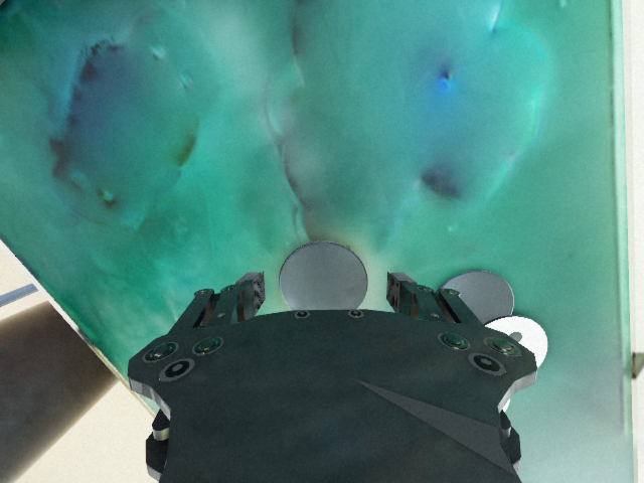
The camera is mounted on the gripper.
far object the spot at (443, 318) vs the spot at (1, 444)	the spot at (1, 444)
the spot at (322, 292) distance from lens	14.8cm
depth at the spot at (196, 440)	3.0cm
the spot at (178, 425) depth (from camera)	3.2cm
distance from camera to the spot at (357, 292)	14.8cm
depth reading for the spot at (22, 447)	16.1cm
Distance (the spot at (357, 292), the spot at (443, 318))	8.3cm
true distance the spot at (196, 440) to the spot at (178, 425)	0.5cm
